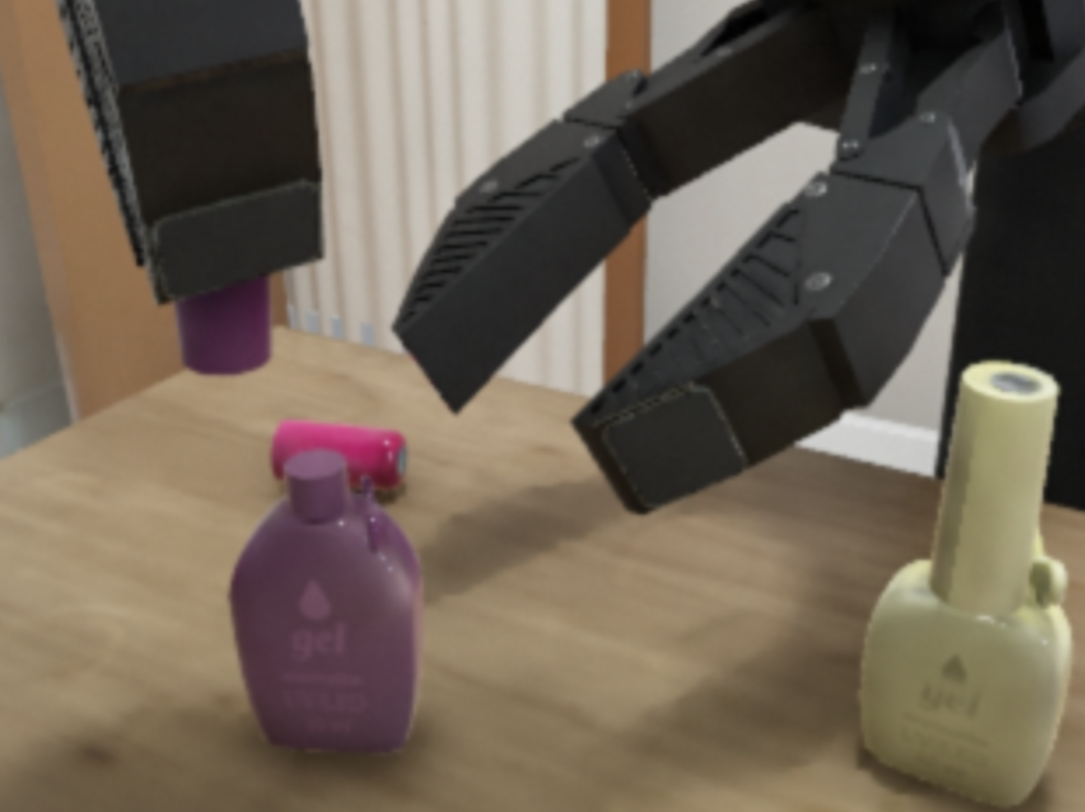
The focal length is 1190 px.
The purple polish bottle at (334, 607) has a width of 4cm.
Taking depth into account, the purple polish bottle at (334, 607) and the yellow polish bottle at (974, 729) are 12cm apart.
